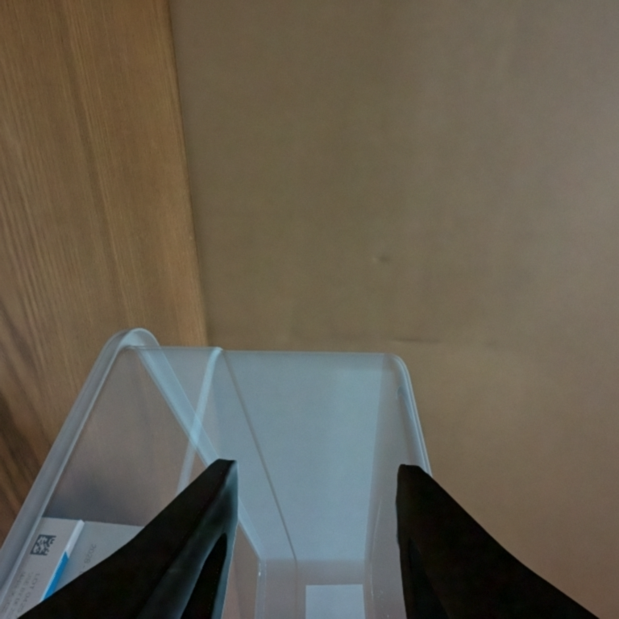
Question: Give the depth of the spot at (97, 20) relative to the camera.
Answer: 10.7 inches.

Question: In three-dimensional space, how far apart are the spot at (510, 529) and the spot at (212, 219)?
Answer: 23.2 inches.

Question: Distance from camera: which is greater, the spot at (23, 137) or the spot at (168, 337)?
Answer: The spot at (168, 337).

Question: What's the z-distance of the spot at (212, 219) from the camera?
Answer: 17.4 inches.

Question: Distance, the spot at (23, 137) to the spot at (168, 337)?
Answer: 8.3 inches.

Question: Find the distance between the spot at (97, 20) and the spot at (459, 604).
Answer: 14.4 inches.

